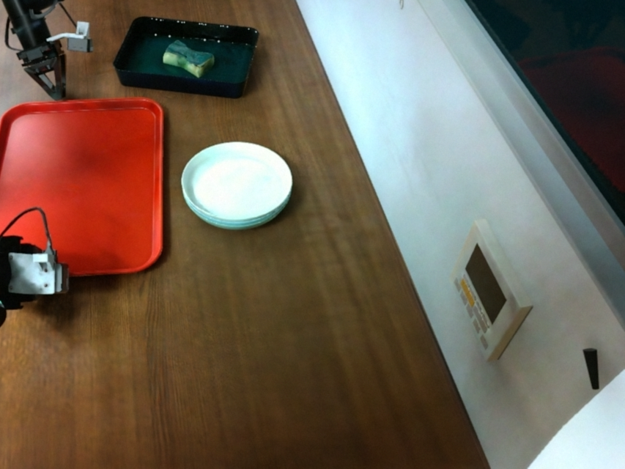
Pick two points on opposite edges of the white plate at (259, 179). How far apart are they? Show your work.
Physical size ≈ 18.5 cm
Edge pixels: (181, 182), (291, 182)
Apparent size = 291 − 181 = 110 px
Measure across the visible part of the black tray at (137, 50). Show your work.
Physical size ≈ 26.6 cm
Edge pixels: (119, 48), (251, 64)
Apparent size = √((251 − 119)² + (64 − 48)²) = 133 px
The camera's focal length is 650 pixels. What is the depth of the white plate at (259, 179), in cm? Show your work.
Depth = focal length × physical size ÷ apparent size = 650 × 18.5 ÷ 110 = 109.3 cm
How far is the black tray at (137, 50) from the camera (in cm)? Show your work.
Depth = focal length × physical size ÷ apparent size = 650 × 26.6 ÷ 133 = 130.0 cm
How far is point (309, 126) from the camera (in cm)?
122.6
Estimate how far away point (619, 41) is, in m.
0.55
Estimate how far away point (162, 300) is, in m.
0.98
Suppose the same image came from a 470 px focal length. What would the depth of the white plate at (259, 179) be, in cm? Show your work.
Depth = focal length × physical size ÷ apparent size = 470 × 18.5 ÷ 110 = 79.0 cm
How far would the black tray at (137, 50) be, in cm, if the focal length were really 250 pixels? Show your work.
Depth = focal length × physical size ÷ apparent size = 250 × 26.6 ÷ 133 = 50.0 cm
